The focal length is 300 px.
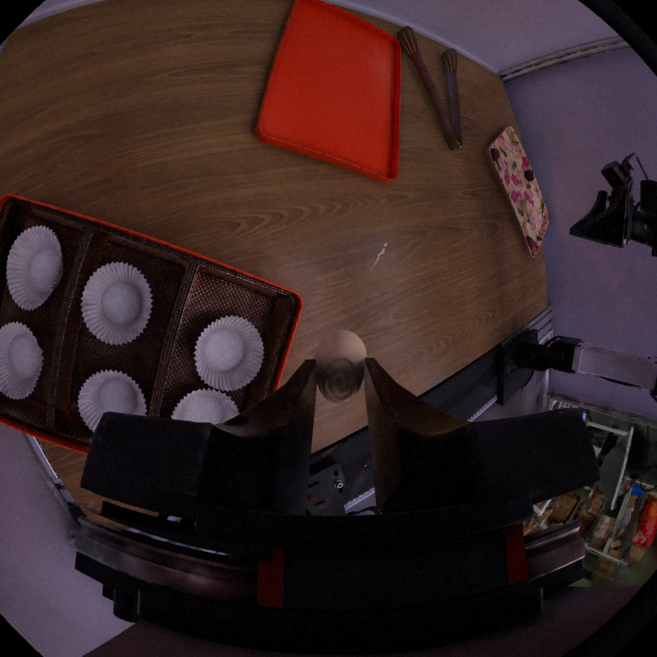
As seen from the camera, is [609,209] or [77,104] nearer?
[77,104]

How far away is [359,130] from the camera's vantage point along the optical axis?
0.354 m

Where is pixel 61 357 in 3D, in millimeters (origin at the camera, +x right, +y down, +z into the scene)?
(-234, 25, 188)

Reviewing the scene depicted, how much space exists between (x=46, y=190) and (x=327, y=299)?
35.5cm

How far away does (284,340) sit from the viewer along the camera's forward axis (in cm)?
28.8

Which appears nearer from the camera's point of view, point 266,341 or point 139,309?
point 139,309

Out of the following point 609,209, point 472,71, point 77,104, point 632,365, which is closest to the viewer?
point 77,104

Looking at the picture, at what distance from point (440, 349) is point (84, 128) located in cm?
58.5

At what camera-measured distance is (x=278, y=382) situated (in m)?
0.276

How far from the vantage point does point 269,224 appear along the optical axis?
0.315m

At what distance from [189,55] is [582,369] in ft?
2.726

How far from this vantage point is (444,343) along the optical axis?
0.479 meters

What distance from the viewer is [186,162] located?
260 mm

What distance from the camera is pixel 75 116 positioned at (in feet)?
0.599

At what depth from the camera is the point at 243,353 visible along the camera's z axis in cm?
31.4

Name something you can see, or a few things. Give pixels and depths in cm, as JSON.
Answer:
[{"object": "pink flower patterned tray", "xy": [512, 175], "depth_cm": 55.8}, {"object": "white oval chocolate", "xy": [338, 382], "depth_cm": 14.1}, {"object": "white pleated paper cup", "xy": [109, 290], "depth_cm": 23.8}]

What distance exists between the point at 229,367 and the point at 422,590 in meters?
0.309

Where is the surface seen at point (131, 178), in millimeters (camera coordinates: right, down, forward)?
(-202, -155, 234)
